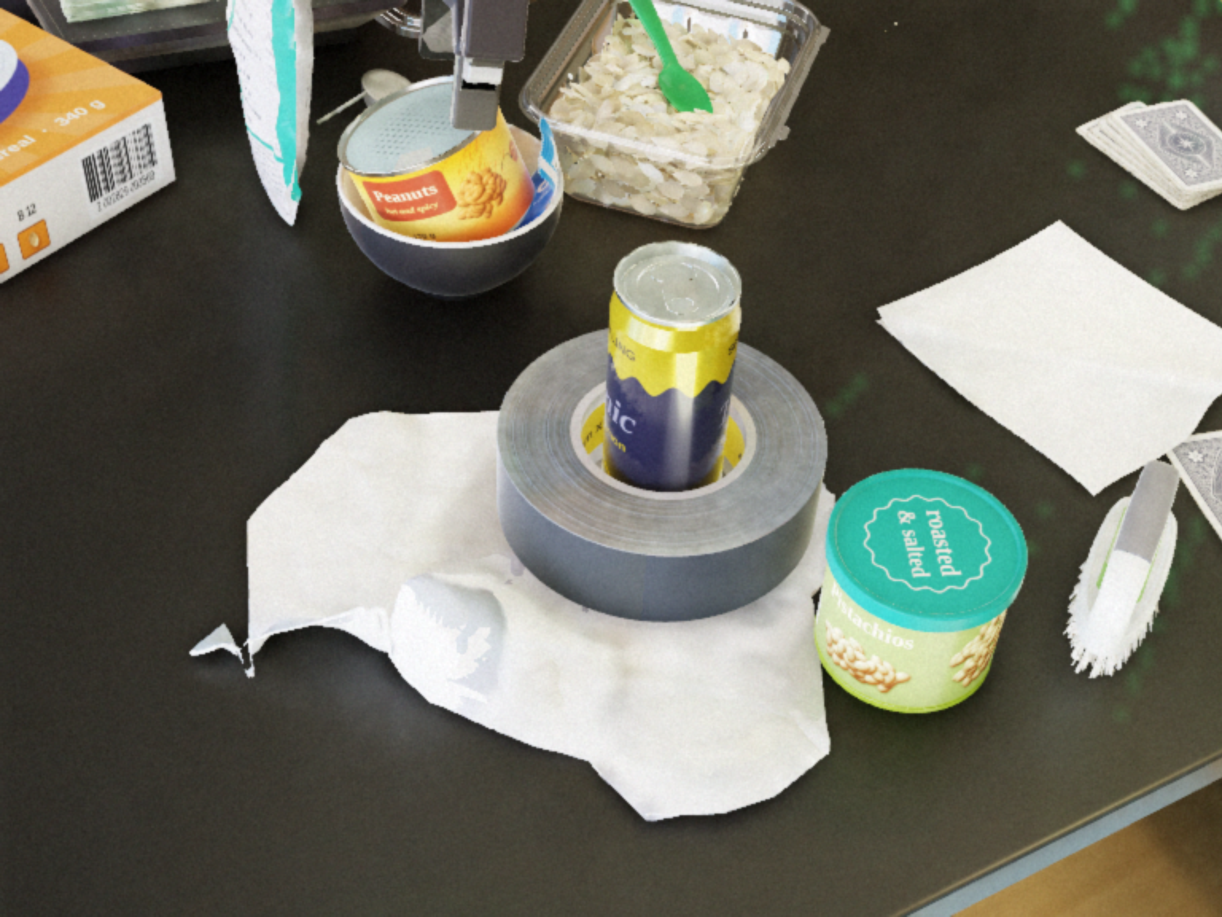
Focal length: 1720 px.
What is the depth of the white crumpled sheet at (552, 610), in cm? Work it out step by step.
Real span ≈ 27.0 cm
Opposite edges: (248, 542), (820, 671)
Apparent span = √((820 − 248)² + (671 − 542)²) = 586 px
Distance from the camera = focal length × real span ÷ apparent span = 1720 × 27.0 ÷ 586 = 79.2 cm
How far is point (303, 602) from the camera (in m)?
0.772
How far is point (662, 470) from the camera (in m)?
0.779
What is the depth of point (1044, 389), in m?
0.931
